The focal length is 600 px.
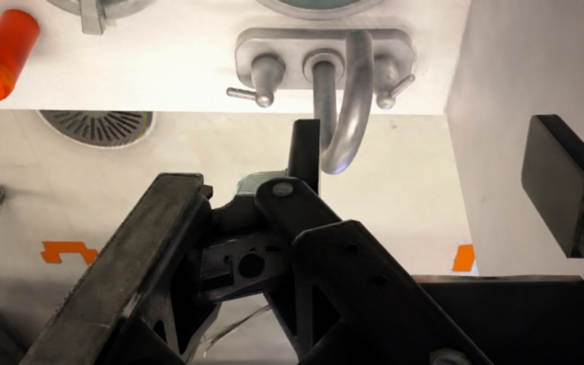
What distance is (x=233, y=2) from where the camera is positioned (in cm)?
51.2

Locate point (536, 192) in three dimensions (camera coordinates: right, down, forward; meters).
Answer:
(0.064, 0.002, 0.159)

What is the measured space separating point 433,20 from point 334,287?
1.545ft

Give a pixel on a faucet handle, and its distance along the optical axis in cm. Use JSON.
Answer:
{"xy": [272, 67], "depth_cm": 52.1}

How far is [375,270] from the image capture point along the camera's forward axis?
0.301 feet

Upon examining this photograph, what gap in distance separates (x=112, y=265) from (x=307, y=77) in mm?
461

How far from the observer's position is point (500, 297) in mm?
97

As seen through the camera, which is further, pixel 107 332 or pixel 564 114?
pixel 564 114

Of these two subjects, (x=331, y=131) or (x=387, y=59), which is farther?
(x=387, y=59)

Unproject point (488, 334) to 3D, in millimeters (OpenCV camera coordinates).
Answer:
(29, 22, 89)

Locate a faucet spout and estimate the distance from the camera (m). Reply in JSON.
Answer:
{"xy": [339, 142], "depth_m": 0.405}

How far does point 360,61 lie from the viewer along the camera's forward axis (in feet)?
1.32

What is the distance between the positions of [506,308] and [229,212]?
0.190 ft

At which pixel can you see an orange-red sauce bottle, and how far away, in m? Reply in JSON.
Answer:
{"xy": [15, 49], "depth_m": 0.490}

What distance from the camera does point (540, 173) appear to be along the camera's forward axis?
0.512ft

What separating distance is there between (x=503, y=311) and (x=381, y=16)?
457 mm

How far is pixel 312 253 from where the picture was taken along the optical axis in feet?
0.32

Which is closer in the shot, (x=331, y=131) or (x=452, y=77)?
(x=331, y=131)

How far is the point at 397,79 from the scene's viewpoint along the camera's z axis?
20.60 inches

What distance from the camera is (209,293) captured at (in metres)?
0.12
